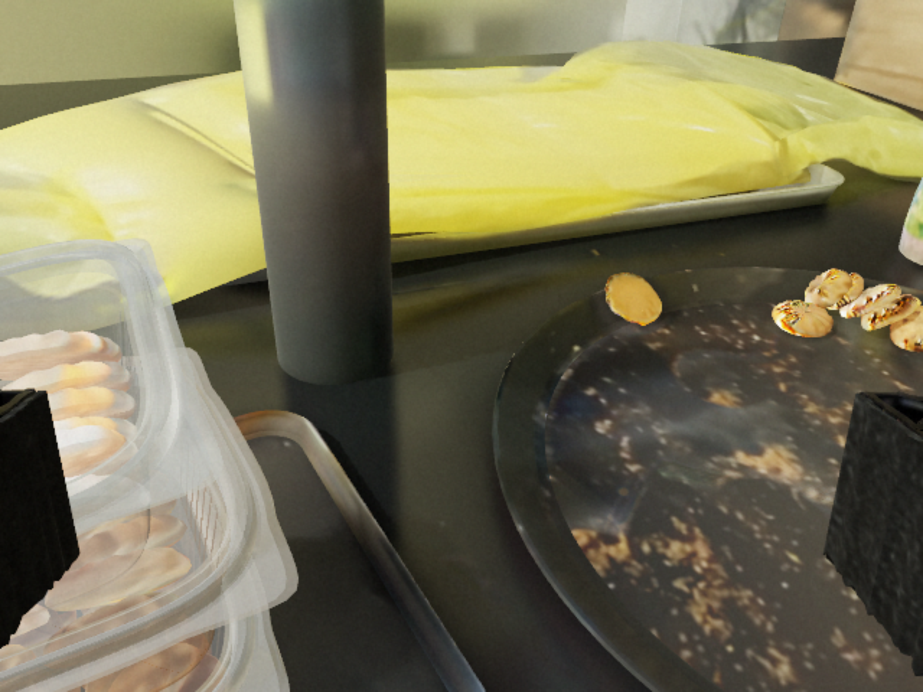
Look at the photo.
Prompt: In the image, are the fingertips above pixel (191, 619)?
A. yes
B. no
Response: A

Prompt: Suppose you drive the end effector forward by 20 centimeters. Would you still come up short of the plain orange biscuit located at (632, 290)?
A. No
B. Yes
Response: B

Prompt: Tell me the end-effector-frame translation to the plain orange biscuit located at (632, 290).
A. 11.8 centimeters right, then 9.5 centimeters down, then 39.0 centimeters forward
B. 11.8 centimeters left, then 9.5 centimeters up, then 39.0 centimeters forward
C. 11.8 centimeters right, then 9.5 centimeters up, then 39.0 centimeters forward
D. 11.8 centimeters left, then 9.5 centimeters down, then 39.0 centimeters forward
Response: A

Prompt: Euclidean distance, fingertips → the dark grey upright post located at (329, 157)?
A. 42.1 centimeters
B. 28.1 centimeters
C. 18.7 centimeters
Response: B

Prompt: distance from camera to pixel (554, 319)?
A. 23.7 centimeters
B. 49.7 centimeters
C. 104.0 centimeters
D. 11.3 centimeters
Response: B

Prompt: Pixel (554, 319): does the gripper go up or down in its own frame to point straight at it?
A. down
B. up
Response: A

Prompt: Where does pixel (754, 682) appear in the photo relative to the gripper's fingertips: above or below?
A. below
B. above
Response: A

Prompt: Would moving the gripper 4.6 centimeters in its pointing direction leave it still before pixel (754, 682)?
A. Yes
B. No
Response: A

